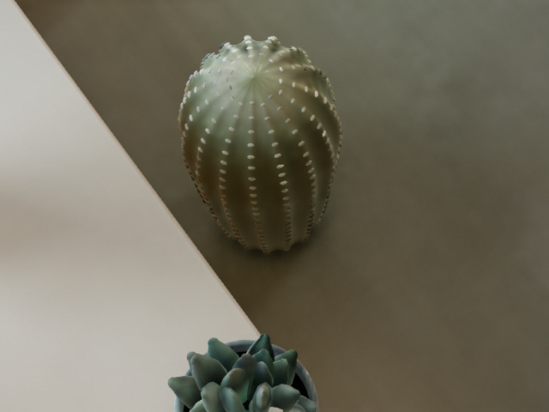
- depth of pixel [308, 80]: 797 millimetres
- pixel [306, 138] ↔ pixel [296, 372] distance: 179 millimetres
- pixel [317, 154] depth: 817 millimetres
